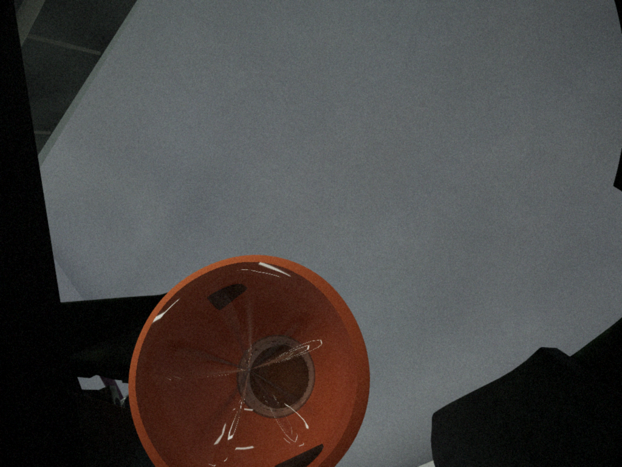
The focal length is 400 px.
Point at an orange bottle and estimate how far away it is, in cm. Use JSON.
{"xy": [241, 366], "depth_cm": 10.5}
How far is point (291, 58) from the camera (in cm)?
53.5
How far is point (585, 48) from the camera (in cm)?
41.3
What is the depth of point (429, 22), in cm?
46.2
